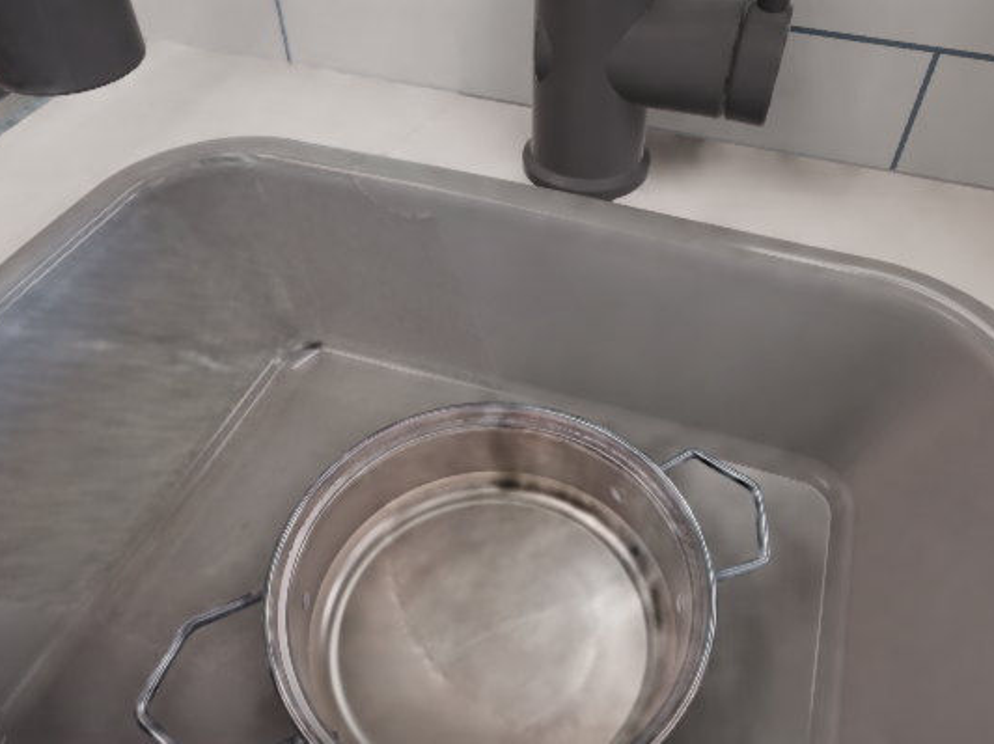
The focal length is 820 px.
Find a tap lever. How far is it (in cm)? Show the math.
Pixel: (761, 71)
Endpoints: (734, 54), (781, 65)
Span in pixels = sqrt((781 - 734)**2 + (65 - 54)**2) = 48 px
Actual span ~ 1.1 cm
Depth = focal length * actual span / span in pixels = 820 * 1.1 / 48 = 18.8 cm
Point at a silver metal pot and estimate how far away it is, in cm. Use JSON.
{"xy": [513, 530], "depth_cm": 22.5}
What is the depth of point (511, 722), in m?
0.190
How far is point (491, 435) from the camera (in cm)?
21.9
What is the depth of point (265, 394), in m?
0.261
